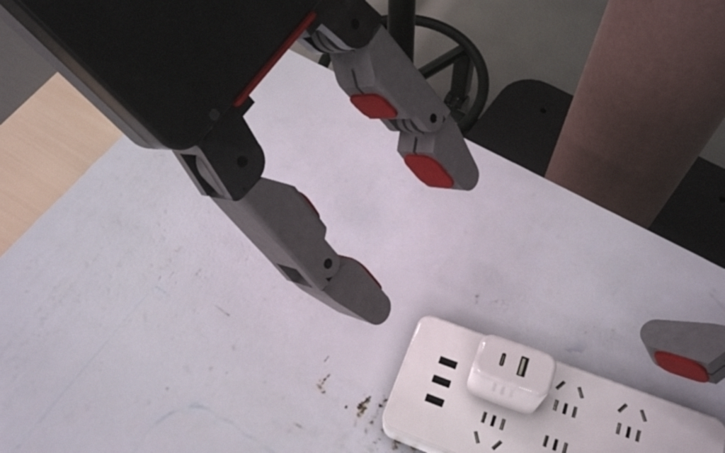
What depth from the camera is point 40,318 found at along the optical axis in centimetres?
54.3

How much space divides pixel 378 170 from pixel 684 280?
0.839ft

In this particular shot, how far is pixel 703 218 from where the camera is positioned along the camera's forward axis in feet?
3.637

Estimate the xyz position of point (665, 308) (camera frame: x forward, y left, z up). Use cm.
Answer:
(52.8, -22.7, -6.2)

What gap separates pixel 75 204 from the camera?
59.0cm

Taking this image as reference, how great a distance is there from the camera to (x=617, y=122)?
735 mm

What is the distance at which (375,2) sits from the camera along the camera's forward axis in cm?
169.7

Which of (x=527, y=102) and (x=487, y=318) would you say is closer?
(x=487, y=318)

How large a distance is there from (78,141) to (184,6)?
36.8 cm

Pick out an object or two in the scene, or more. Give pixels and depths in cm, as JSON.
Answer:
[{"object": "white wall charger", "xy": [510, 386], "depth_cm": 42.7}]

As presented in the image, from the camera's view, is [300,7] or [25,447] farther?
[25,447]

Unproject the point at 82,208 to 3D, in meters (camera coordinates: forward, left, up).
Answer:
(0.588, 0.234, 0.015)

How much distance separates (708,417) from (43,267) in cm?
50.2

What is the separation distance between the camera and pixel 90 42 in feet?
0.971

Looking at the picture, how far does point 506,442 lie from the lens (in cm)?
45.8

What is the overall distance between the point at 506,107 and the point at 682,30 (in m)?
0.621

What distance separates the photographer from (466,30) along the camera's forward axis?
1645mm

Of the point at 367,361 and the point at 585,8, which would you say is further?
the point at 585,8
